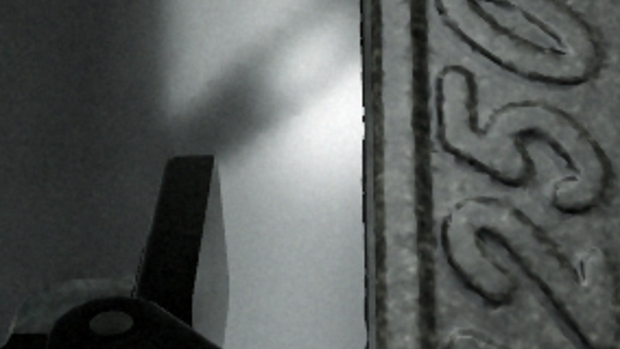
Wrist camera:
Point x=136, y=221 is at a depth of 218 mm.
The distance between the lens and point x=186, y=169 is 153 mm.
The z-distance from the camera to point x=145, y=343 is 114 mm.
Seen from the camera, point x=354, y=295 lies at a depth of 212 mm.
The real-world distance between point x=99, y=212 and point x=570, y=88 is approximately 81 mm.
